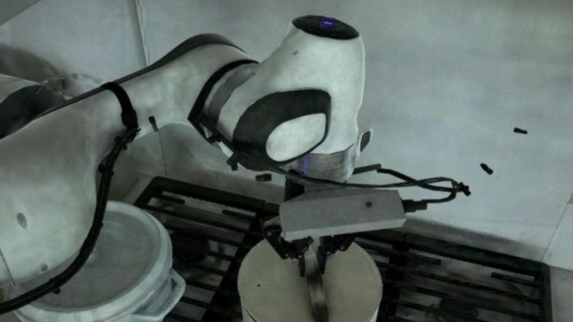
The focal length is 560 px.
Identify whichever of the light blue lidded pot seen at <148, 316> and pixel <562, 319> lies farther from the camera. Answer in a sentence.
I think pixel <562, 319>.
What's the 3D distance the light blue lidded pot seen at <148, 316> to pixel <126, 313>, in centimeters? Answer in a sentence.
I get 3.0 centimeters.
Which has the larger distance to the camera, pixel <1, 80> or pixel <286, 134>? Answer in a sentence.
The farther one is pixel <1, 80>.
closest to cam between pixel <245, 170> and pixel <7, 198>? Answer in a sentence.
Pixel <7, 198> is the nearer one.
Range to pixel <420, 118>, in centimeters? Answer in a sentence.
Pixel <420, 118> sits about 92.0 centimeters away.
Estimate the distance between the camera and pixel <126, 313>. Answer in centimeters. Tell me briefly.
Looks like 74.6 centimeters.
